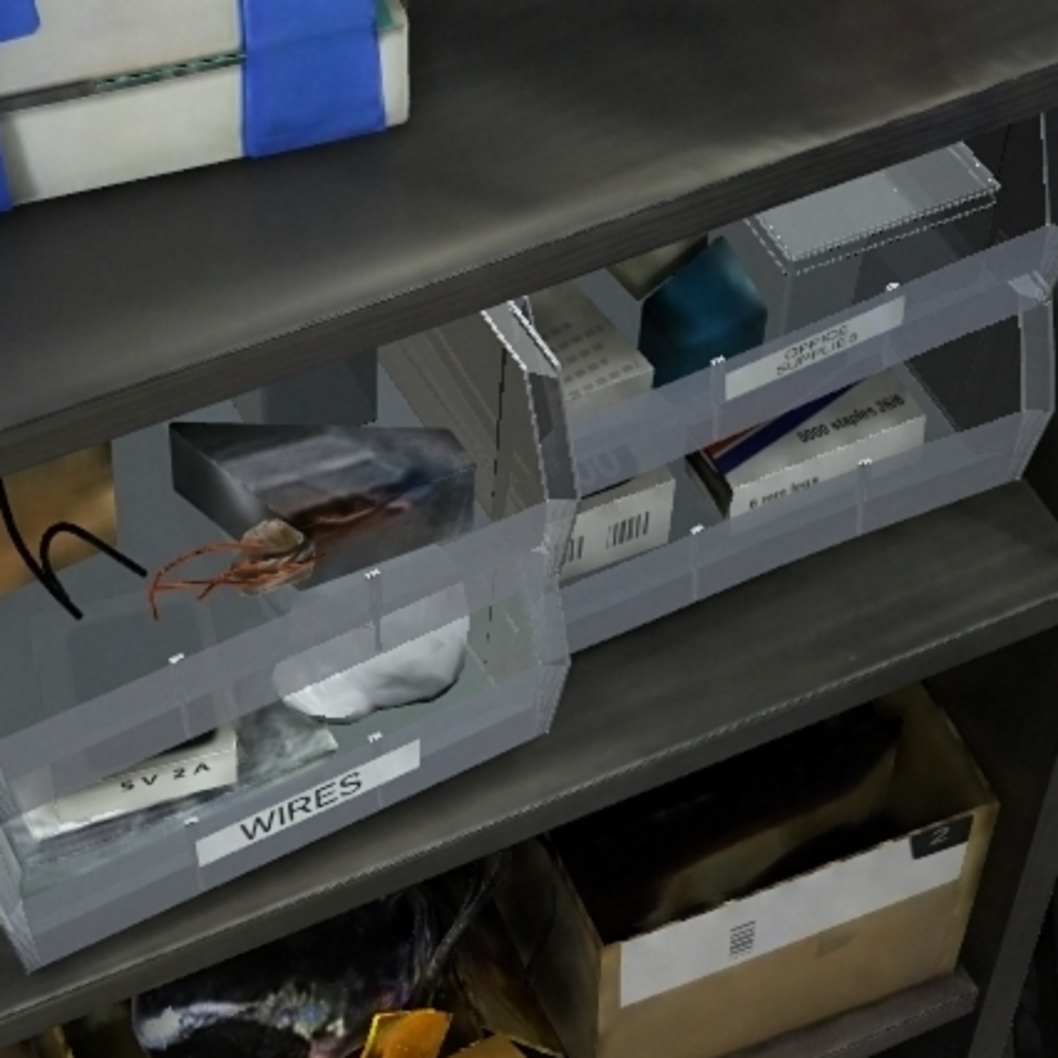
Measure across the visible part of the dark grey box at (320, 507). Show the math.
True size ≈ 12.3 cm
Edge pixels: (194, 504), (474, 511)
Size in pixels = √((474 - 194)² + (511 - 504)²) = 280 px
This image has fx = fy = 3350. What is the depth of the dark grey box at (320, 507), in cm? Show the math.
Depth = focal length · true size / size in pixels = 3350 · 12.3 / 280 = 147.2 cm
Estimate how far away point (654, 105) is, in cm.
126.6
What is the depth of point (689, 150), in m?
1.252
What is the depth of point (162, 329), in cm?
119.5
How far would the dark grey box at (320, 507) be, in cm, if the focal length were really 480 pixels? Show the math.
Depth = focal length · true size / size in pixels = 480 · 12.3 / 280 = 21.1 cm
